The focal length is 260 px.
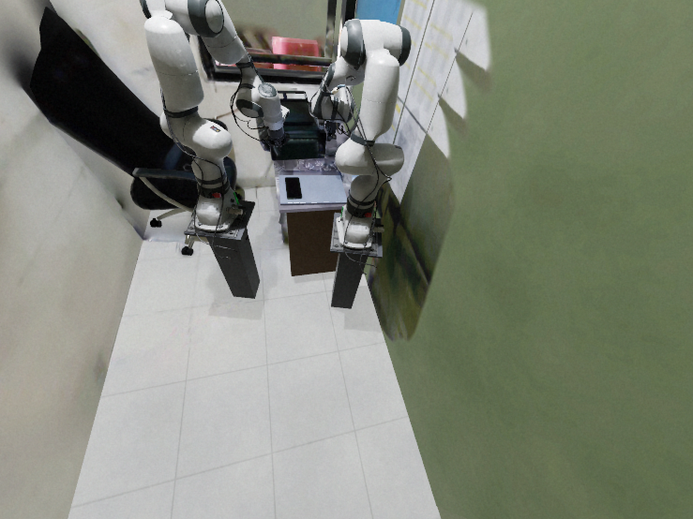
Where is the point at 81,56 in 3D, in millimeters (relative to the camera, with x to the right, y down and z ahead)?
(-1281, -987, 1279)

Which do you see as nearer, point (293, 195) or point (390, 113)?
point (390, 113)

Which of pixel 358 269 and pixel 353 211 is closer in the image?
pixel 353 211

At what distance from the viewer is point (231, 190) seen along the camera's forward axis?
111.4cm

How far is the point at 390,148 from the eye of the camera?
920mm

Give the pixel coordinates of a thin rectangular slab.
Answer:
(309,190)

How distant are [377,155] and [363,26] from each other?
0.342 m

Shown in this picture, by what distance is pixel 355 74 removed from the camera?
928mm

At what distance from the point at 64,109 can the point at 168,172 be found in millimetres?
431

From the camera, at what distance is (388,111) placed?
80.8 centimetres

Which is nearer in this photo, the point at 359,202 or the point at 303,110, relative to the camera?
the point at 359,202

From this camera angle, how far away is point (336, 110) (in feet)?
3.683

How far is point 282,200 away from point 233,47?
579 mm

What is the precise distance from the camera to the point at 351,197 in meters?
1.063

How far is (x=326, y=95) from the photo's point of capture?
3.440 feet

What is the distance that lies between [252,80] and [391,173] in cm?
70.1

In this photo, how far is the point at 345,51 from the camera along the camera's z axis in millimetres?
765

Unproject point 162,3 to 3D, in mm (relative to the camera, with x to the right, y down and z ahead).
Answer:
(-469, -659, 675)

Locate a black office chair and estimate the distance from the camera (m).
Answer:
(67, 99), 1.181 m
